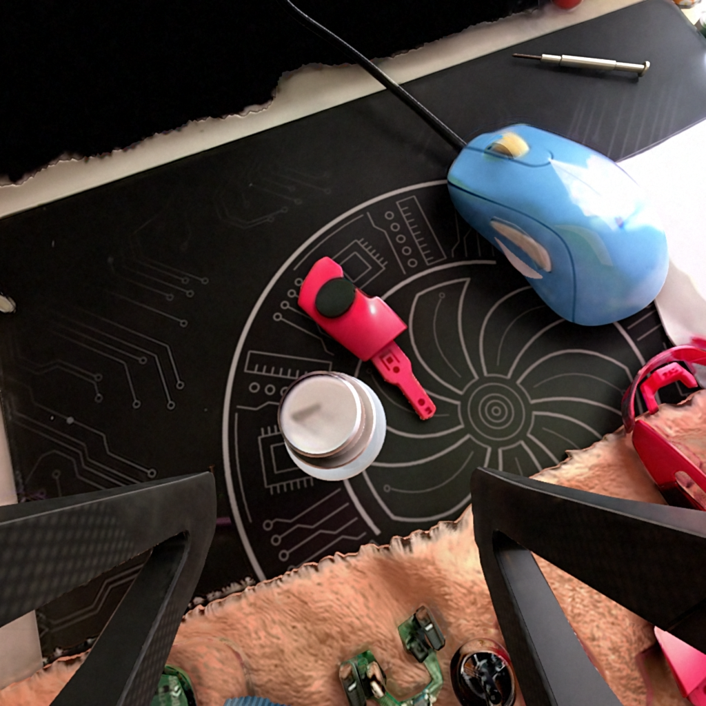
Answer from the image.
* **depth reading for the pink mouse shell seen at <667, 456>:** 6 inches.
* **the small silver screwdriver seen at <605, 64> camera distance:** 8 inches.
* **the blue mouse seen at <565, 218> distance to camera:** 6 inches.
